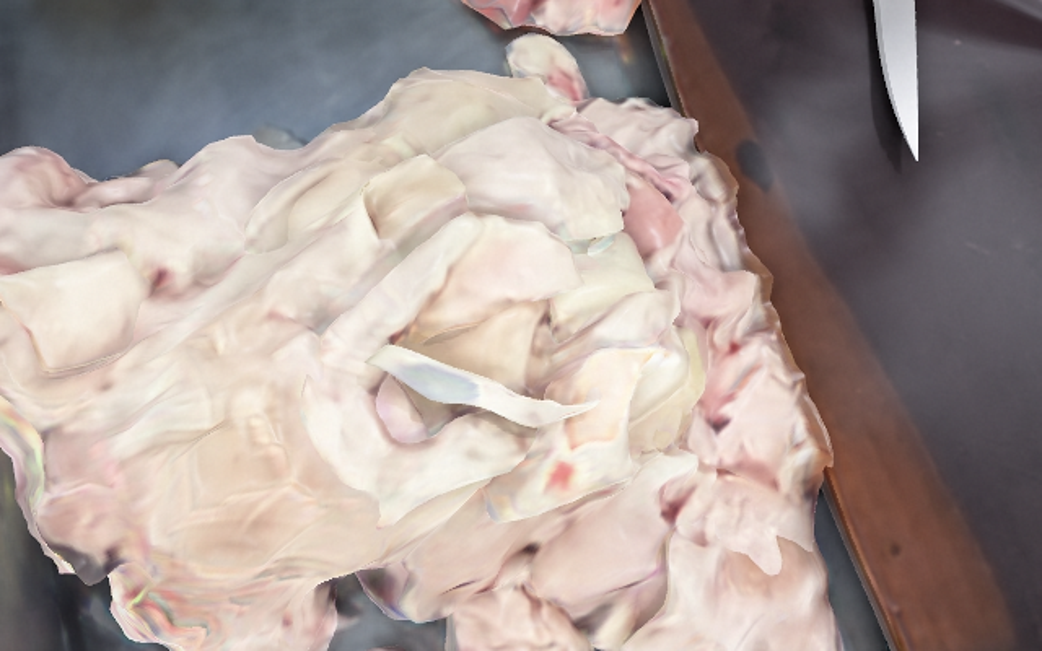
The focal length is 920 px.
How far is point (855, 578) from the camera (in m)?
0.40
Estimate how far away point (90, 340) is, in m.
0.35
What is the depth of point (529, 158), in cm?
32.4
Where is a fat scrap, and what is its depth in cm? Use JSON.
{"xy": [44, 298], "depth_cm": 34.4}
